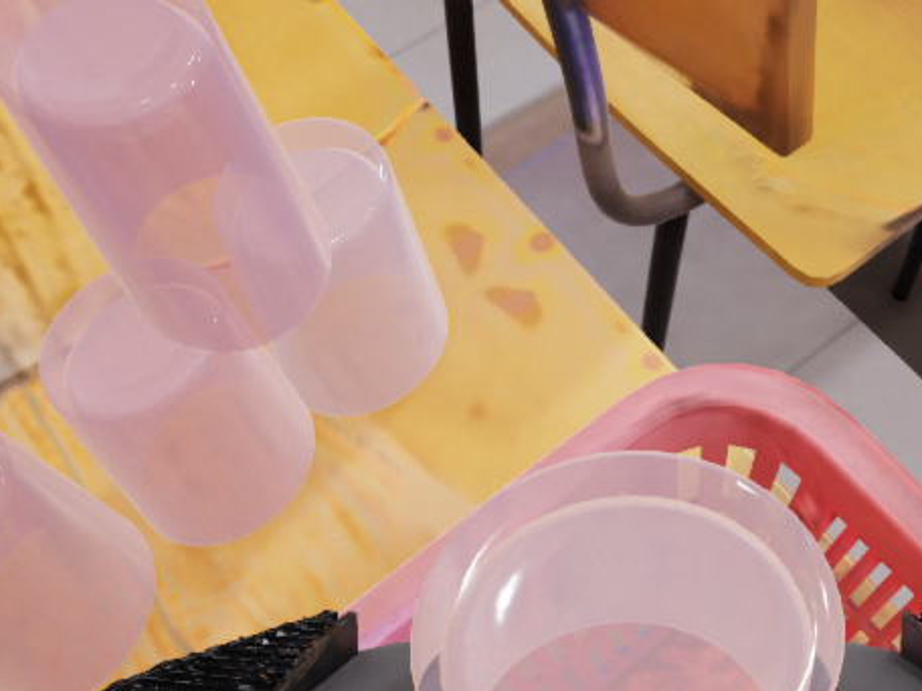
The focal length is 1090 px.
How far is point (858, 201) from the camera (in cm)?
61.1
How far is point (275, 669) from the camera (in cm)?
14.0
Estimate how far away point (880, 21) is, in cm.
68.4
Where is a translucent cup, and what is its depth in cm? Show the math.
Pixel: (692, 617)
Opposite edges: (410, 629), (844, 629)
Size in pixels = 844 − 410 = 434 px
Actual size ≈ 5.4 cm
Depth = focal length × actual size / size in pixels = 1090 × 5.4 / 434 = 13.6 cm
